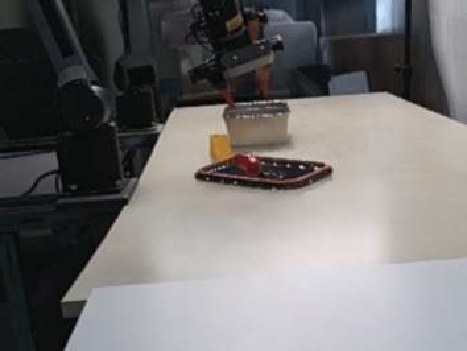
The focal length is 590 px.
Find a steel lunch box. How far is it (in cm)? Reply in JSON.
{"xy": [257, 127], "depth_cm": 127.2}
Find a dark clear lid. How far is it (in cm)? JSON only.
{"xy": [285, 170], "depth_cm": 103.7}
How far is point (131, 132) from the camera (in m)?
1.50
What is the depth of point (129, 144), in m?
1.50
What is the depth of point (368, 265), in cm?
63.2
